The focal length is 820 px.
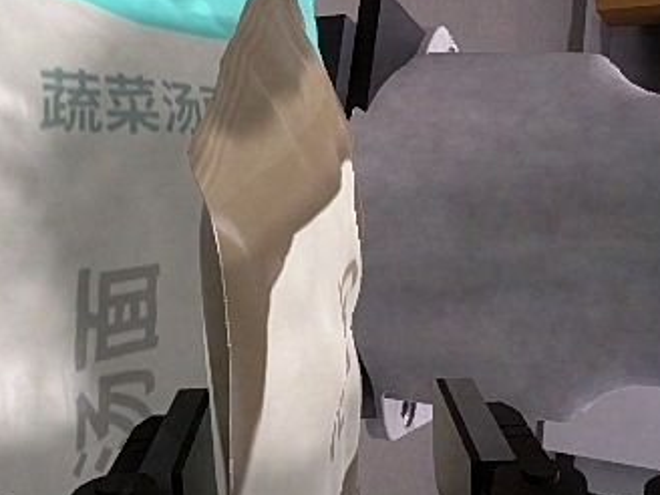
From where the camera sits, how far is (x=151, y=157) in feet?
0.52

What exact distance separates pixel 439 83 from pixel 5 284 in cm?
22.9

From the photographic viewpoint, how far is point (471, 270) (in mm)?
296

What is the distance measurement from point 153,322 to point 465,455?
69 millimetres

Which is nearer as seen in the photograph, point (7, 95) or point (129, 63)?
point (7, 95)

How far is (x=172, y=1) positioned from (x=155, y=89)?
32 mm

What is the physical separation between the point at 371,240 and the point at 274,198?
0.631 feet

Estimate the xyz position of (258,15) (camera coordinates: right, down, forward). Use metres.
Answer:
(-0.011, -0.036, 0.129)

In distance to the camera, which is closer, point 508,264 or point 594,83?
point 508,264

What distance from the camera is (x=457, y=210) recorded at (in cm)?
29.7

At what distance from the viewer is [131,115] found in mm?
155

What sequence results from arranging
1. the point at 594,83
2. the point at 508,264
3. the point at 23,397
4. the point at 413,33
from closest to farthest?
1. the point at 23,397
2. the point at 508,264
3. the point at 594,83
4. the point at 413,33

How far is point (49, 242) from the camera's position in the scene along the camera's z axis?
0.14 metres

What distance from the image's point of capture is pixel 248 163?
0.11 m

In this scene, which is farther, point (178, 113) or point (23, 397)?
point (178, 113)

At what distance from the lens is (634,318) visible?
27.9cm

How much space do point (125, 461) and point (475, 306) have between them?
0.624ft

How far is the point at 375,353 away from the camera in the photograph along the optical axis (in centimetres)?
32.6

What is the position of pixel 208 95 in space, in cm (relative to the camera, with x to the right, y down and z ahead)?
(-2.6, -3.2, 17.6)

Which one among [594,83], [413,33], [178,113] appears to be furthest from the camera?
[413,33]

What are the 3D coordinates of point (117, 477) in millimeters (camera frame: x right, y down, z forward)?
(-29, 32, 112)

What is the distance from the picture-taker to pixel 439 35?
1.219ft

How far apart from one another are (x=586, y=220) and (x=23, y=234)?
19.7 centimetres
